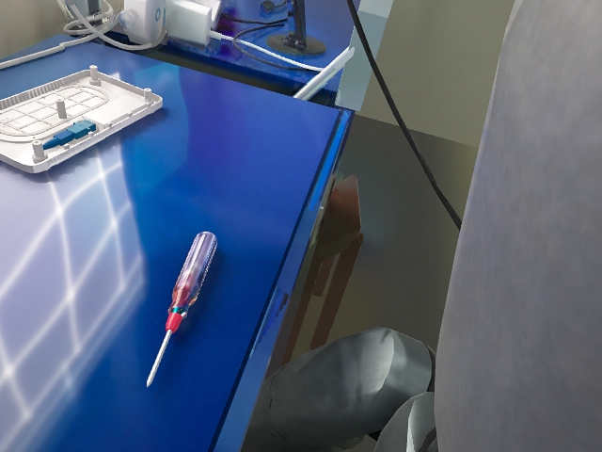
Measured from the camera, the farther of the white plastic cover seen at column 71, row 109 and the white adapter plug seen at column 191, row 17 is the white adapter plug.
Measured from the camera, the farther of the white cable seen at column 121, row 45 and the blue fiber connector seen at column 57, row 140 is the white cable.
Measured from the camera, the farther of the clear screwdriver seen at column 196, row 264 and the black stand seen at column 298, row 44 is the black stand.
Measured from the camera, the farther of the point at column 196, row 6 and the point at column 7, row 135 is the point at column 196, row 6.
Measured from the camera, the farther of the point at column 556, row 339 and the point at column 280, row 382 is the point at column 280, row 382.
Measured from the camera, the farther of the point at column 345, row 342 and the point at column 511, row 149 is the point at column 345, row 342.
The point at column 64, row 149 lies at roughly 14.8 inches from the camera.
